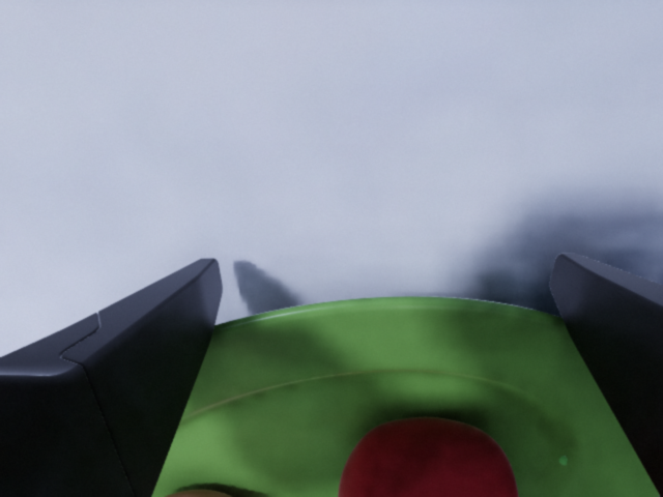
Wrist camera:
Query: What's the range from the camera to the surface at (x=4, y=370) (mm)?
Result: 60
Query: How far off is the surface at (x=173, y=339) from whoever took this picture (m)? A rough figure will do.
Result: 0.09
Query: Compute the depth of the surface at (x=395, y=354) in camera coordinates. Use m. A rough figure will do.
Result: 0.11
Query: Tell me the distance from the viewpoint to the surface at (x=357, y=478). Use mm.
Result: 116
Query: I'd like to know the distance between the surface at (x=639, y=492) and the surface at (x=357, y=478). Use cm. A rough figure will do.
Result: 9
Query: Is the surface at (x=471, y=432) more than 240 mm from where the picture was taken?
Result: no
